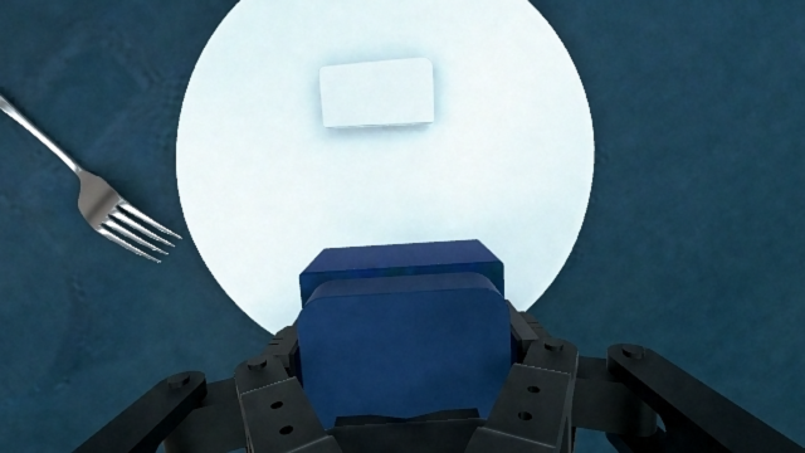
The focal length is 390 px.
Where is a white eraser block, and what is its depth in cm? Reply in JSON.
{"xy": [409, 87], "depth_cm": 18.9}
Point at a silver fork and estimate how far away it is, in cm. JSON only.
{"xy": [94, 209], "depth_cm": 19.9}
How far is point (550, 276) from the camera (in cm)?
20.0
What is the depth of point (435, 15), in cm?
18.9
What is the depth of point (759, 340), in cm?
22.5
